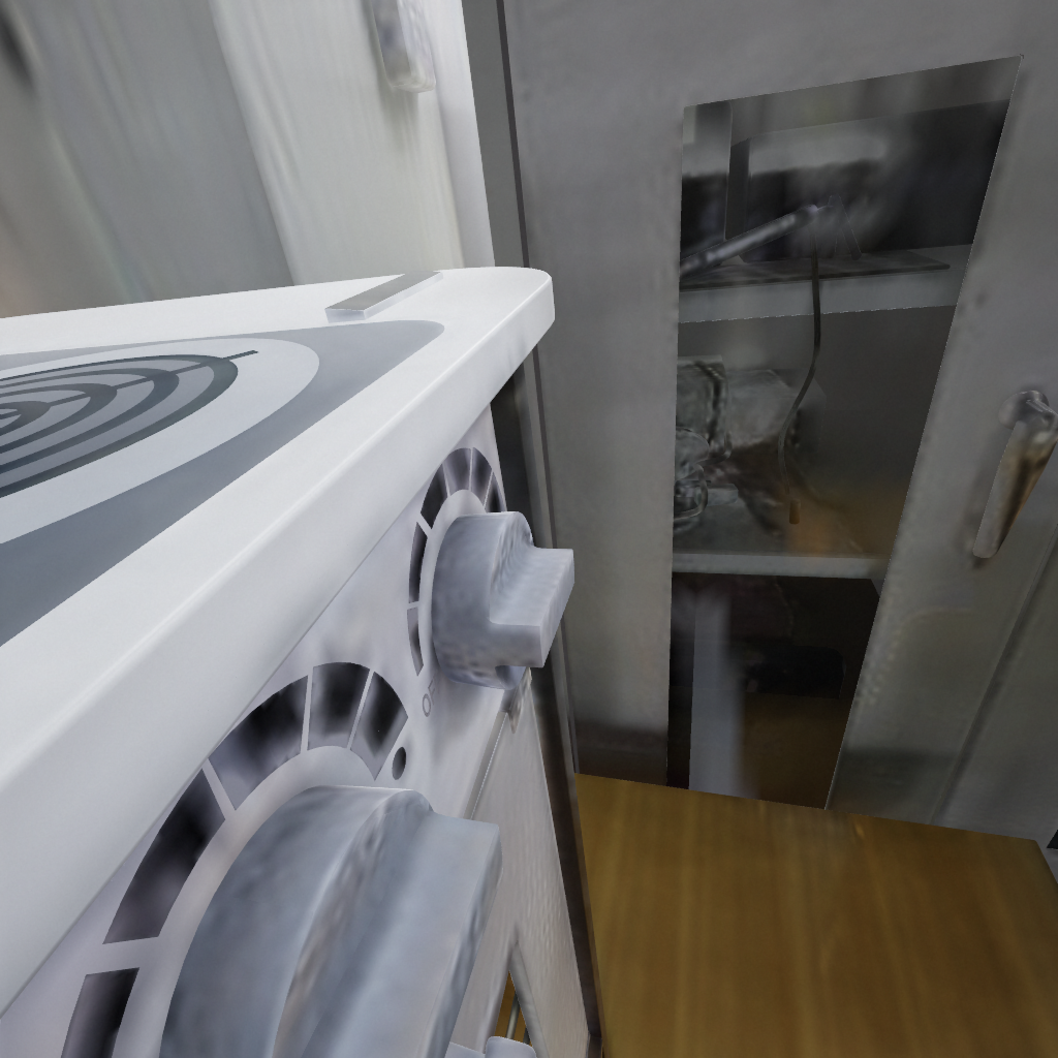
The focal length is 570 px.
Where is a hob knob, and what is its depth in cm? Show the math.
Location: (501, 569)
Endpoints: (487, 686), (514, 511)
Size in pixels = √((514 − 487)² + (686 − 511)²) = 177 px
True size ≈ 3.8 cm
Distance = focal length × true size / size in pixels = 570 × 3.8 / 177 = 12.2 cm
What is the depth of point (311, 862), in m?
0.060
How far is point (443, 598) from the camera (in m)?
0.111
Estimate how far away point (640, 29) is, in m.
0.361
